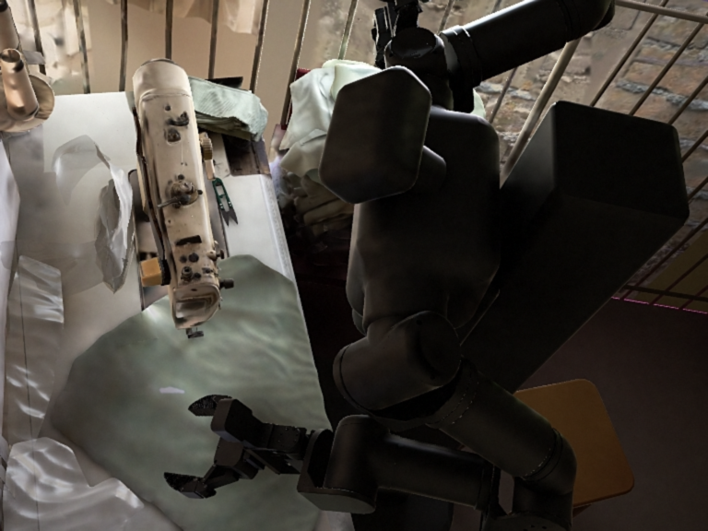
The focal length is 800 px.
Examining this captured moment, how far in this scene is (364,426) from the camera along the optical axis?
1.110 metres

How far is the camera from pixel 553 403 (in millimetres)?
1996

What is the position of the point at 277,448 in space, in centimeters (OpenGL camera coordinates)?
(-10.9, -25.9, -113.0)

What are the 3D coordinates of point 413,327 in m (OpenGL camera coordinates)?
(0.065, -0.068, -0.876)

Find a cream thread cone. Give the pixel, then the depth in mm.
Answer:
(15, 76), 1286 mm

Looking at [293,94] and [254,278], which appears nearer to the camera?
[254,278]

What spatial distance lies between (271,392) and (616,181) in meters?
0.849

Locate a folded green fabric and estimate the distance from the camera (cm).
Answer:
(219, 94), 180.4 cm

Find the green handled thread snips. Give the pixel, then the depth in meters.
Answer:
(225, 214), 1.723 meters

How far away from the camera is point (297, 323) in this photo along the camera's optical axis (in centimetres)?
162.1

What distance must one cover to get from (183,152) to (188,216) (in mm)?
147

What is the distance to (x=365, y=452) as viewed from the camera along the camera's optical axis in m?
1.091

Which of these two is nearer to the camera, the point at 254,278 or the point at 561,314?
the point at 561,314

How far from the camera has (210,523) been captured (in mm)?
1394

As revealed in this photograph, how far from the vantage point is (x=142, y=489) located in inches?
55.12

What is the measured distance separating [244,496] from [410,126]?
819mm

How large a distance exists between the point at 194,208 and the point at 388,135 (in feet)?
2.177

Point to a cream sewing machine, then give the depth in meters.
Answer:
(195, 230), 1.428 meters

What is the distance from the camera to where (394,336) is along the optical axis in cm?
88.8

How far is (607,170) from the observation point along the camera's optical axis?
91.1 centimetres

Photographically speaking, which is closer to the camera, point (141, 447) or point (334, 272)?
point (141, 447)
